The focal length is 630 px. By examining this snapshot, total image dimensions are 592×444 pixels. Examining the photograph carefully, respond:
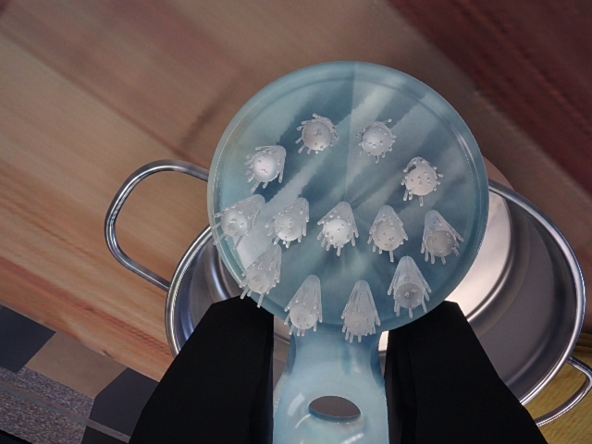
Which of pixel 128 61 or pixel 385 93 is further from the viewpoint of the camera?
pixel 128 61

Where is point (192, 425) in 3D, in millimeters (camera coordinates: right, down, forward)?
(-13, 26, 81)

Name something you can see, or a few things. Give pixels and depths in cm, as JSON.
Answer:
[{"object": "light blue brush", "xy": [314, 172], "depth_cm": 9.0}]

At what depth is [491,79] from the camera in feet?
0.46

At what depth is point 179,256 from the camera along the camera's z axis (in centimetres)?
17.4

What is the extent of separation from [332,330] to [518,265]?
0.09m

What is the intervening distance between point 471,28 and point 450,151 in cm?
5.9

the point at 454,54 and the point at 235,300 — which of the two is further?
the point at 454,54

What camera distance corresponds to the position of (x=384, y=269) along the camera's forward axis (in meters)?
0.09

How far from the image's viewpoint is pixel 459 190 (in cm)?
8.9

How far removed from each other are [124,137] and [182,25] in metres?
0.03

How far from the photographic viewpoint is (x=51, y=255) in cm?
17.4

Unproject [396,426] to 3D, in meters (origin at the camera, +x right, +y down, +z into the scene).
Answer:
(0.016, 0.032, 0.100)

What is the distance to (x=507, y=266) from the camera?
174 mm

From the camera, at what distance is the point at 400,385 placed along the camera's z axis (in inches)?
3.68

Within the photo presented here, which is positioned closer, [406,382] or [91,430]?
[406,382]

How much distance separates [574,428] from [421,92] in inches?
6.34

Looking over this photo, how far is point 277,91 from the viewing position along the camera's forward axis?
89 mm
